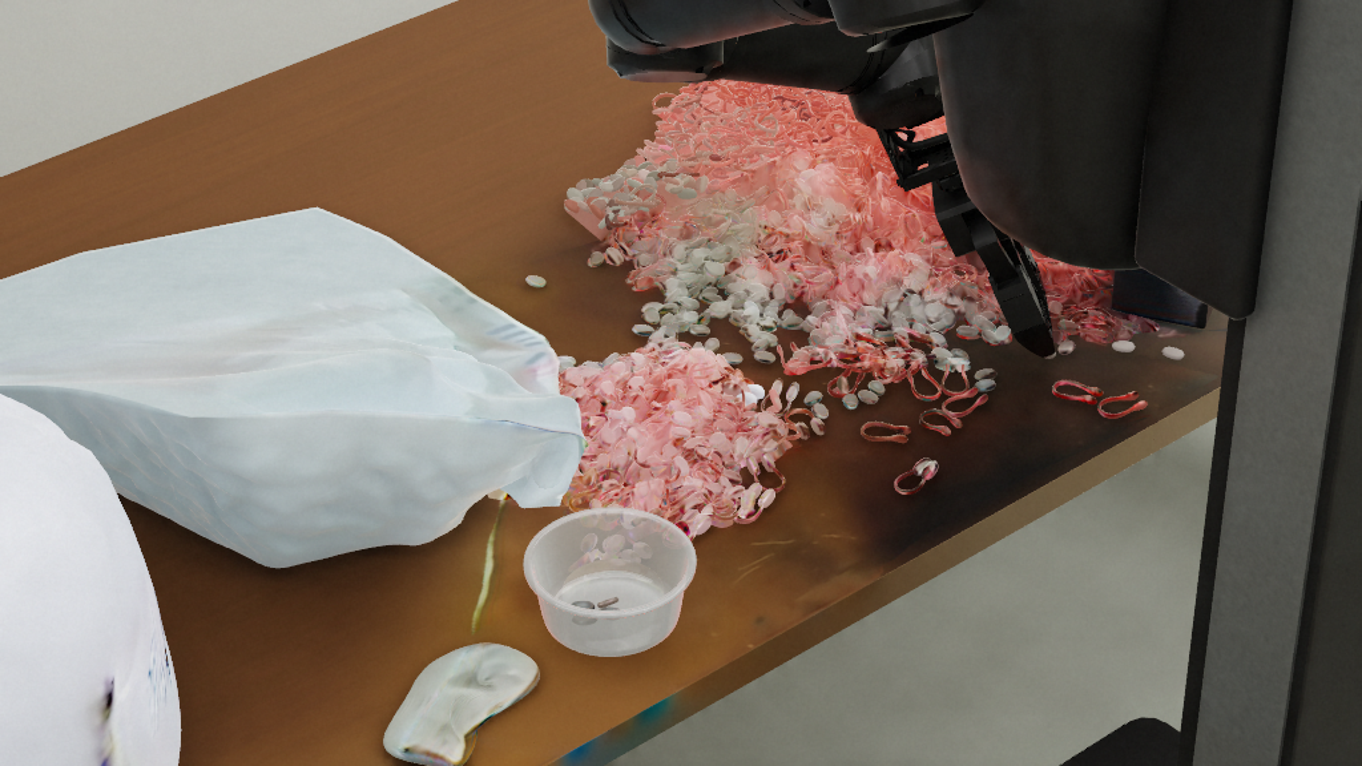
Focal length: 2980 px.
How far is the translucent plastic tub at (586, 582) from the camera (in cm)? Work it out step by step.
True span ≈ 11.1 cm
Endpoints: (528, 582), (690, 582)
Span in pixels = 690 - 528 = 162 px
Depth = focal length * true span / span in pixels = 2980 * 11.1 / 162 = 204.2 cm
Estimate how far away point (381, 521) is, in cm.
210.3
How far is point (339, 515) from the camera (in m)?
2.084
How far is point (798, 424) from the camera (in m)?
2.268
